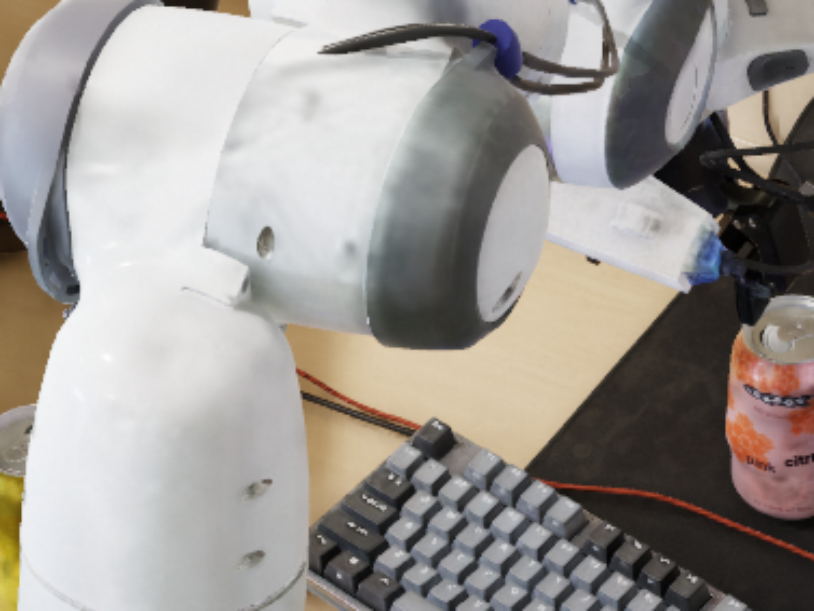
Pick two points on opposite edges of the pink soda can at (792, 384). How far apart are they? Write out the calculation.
Actual size ≈ 12.6 cm
Opposite edges: (781, 517), (801, 295)
Size in the image = sqrt((801 - 781)^2 + (517 - 295)^2) = 223 px
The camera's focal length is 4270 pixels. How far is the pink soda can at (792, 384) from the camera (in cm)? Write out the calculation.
Depth = focal length * actual size / size in the image = 4270 * 12.6 / 223 = 241.3 cm
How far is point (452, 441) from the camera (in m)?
2.396
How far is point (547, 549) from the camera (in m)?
2.329
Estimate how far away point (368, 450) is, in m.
2.441
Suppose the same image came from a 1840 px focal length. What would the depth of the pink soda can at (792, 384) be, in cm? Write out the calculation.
Depth = focal length * actual size / size in the image = 1840 * 12.6 / 223 = 104.0 cm
